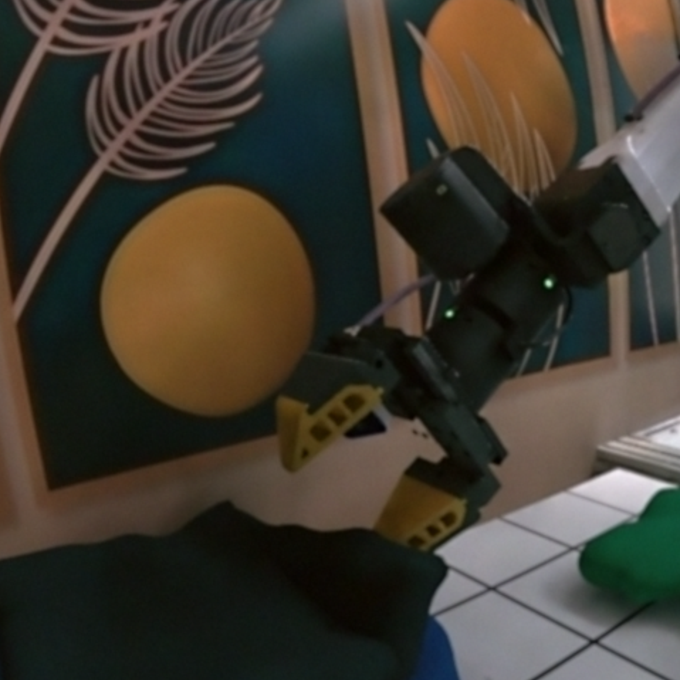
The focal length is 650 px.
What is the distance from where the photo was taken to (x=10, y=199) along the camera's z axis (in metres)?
0.412

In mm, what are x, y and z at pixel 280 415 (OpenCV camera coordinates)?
(-32, 40, 349)

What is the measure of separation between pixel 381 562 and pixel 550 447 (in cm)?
45.9

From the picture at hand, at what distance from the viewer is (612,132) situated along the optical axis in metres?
0.760

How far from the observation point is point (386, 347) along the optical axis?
358mm

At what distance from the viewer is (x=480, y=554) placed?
20.24 inches

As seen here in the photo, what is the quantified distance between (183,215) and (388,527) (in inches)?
10.78

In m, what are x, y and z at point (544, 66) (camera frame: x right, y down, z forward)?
(0.235, -0.319, 0.687)

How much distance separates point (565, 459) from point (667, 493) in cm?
23.8

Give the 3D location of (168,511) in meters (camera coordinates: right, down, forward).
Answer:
(-0.135, 0.133, 0.486)

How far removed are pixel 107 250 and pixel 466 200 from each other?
9.94 inches

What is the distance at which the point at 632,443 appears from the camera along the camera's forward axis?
781mm

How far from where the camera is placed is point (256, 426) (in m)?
0.524

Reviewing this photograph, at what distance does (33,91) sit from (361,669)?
0.429 m

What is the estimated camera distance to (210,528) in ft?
1.429

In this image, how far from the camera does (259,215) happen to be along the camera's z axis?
1.689 feet

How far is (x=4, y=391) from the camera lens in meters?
0.416
